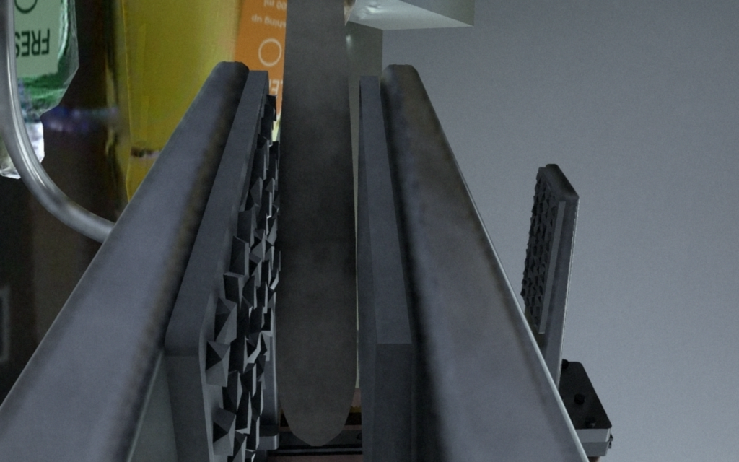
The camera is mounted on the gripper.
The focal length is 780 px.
The straight-line distance between the metal spoon at x=304, y=187 and the spot at pixel x=29, y=74 is 44.4 cm.
The estimated distance from the spot at pixel x=600, y=284 to the spot at pixel x=299, y=146 is 105.1 cm.
The segment joining the spot at pixel x=154, y=347 and the spot at pixel x=719, y=197 has a length of 106.8 cm.
